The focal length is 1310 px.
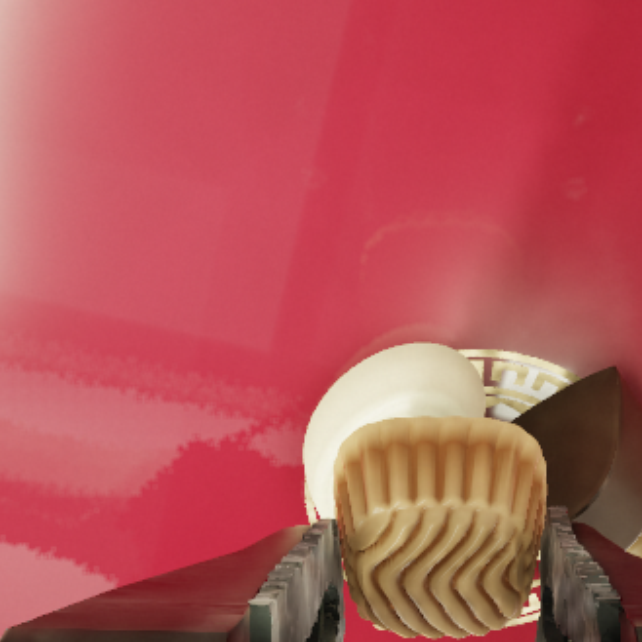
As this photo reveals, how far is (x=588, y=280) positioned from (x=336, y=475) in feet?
0.186

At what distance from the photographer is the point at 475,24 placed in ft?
0.654

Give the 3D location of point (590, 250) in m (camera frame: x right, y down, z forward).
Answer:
(0.045, -0.012, 0.216)

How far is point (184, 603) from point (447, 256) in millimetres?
103

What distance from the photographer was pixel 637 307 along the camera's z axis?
0.722 ft

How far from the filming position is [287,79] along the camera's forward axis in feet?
0.677

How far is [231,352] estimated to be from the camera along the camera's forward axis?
231mm

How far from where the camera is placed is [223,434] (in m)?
0.239

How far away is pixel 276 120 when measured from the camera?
21.0 centimetres

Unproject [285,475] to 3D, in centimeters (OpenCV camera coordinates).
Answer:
(-0.6, 2.8, 24.3)

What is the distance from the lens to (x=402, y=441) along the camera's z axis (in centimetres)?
19.0

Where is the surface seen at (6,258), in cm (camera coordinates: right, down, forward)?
(-5.2, -1.1, 22.6)

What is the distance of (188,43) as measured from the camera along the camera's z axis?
0.205 metres

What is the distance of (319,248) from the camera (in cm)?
22.0
